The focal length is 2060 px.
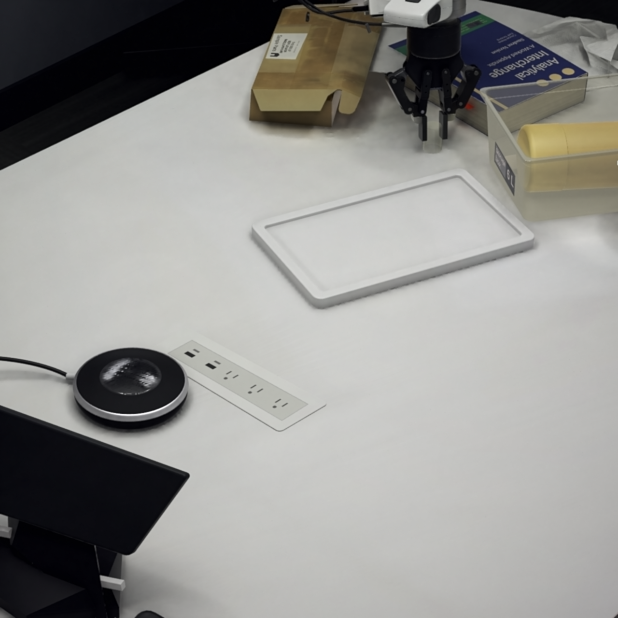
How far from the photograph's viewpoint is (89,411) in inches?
94.07

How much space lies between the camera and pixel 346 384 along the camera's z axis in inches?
97.35

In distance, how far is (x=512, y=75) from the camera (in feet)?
9.814

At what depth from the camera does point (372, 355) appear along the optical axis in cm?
252.1

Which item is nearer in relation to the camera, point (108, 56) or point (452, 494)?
point (452, 494)

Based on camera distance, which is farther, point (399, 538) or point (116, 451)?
point (399, 538)

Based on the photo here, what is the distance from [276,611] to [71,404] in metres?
0.417

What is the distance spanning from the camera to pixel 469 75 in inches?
112.78

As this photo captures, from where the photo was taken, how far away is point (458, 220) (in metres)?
2.749

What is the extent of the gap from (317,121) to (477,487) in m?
0.799

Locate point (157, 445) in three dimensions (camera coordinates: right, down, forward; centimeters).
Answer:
(-17.4, 15.7, 237.2)

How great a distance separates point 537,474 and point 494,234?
474 millimetres

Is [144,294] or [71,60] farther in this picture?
[71,60]

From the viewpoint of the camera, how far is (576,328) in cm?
257.7

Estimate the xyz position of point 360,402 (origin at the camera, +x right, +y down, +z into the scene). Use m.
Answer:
(0.061, 0.111, 2.445)

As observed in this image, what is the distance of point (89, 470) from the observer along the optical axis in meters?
2.103

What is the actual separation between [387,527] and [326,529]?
0.068 metres

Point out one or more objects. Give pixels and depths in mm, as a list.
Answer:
- small translucent cylinder (434, 146): 2896 mm
- white rectangular slab (430, 230): 2728 mm
- black round speaker puck (136, 385): 2408 mm
